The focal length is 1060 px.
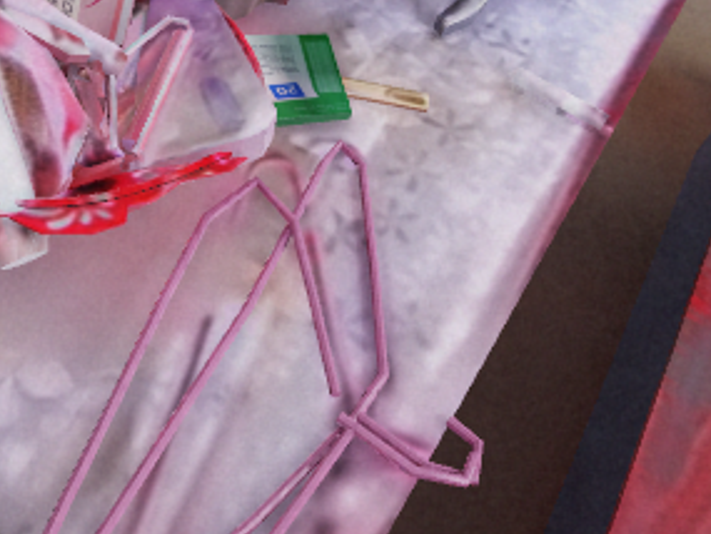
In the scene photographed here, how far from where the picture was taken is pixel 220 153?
665 millimetres

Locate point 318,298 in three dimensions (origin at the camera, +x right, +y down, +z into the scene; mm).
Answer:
(-25, 20, 694)

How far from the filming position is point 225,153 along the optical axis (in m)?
0.667

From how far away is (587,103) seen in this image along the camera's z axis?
892mm

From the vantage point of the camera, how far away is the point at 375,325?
708mm

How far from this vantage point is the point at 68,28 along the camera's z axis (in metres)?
0.640

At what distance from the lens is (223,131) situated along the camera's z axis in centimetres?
66.8

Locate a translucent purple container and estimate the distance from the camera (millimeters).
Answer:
(228,96), 687 millimeters

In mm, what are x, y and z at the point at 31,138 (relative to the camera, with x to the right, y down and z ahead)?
(-196, -77, 620)

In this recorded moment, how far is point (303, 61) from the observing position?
0.839 m

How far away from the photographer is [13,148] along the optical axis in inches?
24.04
